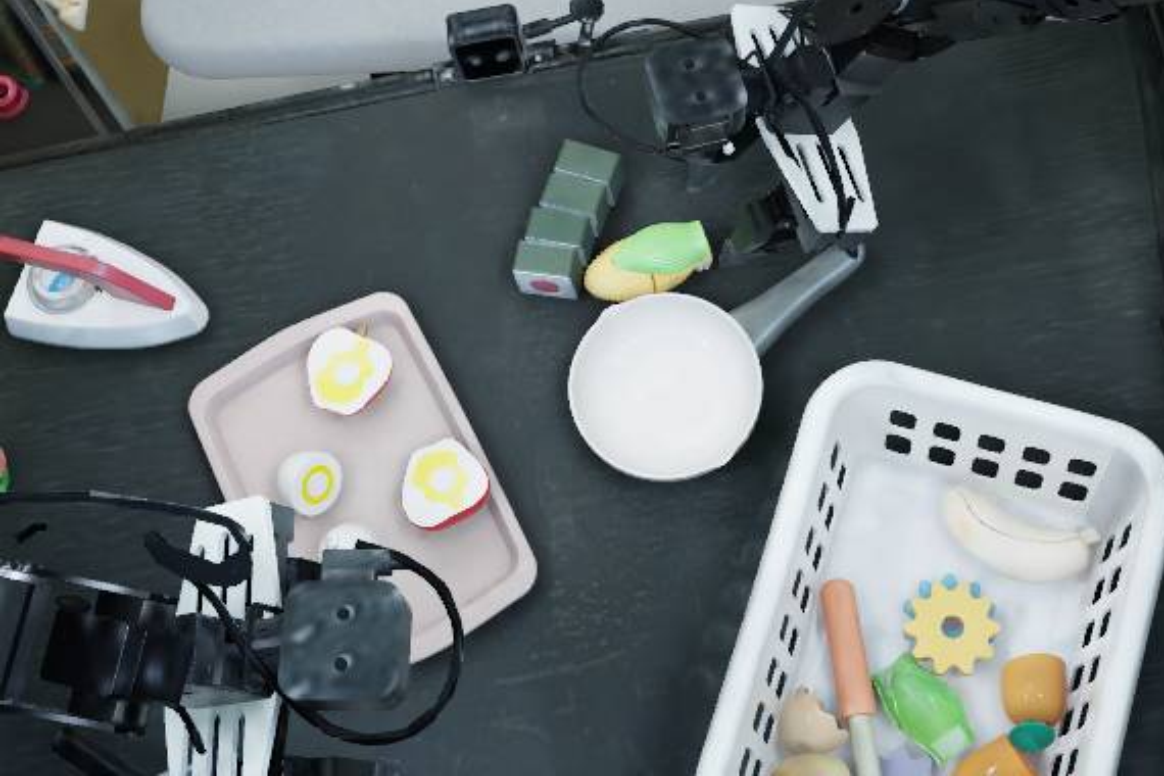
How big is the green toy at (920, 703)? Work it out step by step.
Real size ≈ 5.7 cm
Edge pixels: (891, 674), (965, 748)
Size in pixels = √((965 - 891)² + (748 - 674)²) = 105 px
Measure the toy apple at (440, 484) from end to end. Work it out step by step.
Real size ≈ 5.2 cm
Edge pixels: (402, 504), (481, 464)
Size in pixels = √((481 - 402)² + (504 - 464)²) = 89 px
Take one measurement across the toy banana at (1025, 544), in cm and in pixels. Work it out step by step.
Real size ≈ 8.5 cm
Edge pixels: (941, 517), (1088, 565)
Size in pixels = √((1088 - 941)² + (565 - 517)²) = 155 px
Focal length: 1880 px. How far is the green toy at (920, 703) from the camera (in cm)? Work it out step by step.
Depth = focal length × real size / size in pixels = 1880 × 5.7 / 105 = 102.1 cm
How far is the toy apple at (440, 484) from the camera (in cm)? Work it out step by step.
Depth = focal length × real size / size in pixels = 1880 × 5.2 / 89 = 109.8 cm
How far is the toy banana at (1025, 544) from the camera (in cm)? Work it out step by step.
Depth = focal length × real size / size in pixels = 1880 × 8.5 / 155 = 103.1 cm
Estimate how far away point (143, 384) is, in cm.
117.9
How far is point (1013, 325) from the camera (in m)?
1.143
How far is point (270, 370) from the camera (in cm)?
116.9
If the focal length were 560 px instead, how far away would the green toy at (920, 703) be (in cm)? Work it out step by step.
Depth = focal length × real size / size in pixels = 560 × 5.7 / 105 = 30.4 cm
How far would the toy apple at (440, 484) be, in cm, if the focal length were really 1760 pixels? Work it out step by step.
Depth = focal length × real size / size in pixels = 1760 × 5.2 / 89 = 102.8 cm
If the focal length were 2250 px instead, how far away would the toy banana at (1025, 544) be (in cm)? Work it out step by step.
Depth = focal length × real size / size in pixels = 2250 × 8.5 / 155 = 123.4 cm
